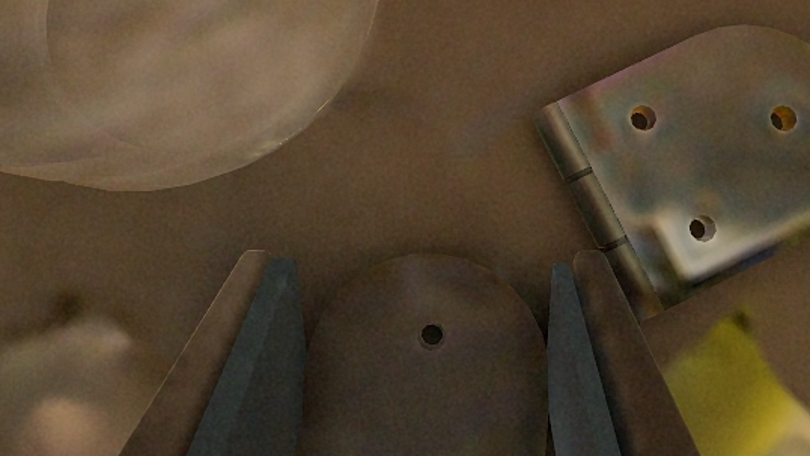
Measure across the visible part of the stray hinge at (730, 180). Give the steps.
True span ~ 3.3 cm
Edges: (664, 49), (769, 257)
Span in pixels = sqrt((769 - 664)**2 + (257 - 49)**2) = 233 px
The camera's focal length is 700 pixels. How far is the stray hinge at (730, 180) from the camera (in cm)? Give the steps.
Distance from the camera = focal length * true span / span in pixels = 700 * 3.3 / 233 = 9.9 cm
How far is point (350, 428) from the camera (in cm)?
9.2
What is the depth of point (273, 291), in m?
0.082
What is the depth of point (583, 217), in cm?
10.1
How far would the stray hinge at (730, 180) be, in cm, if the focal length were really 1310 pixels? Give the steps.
Distance from the camera = focal length * true span / span in pixels = 1310 * 3.3 / 233 = 18.6 cm
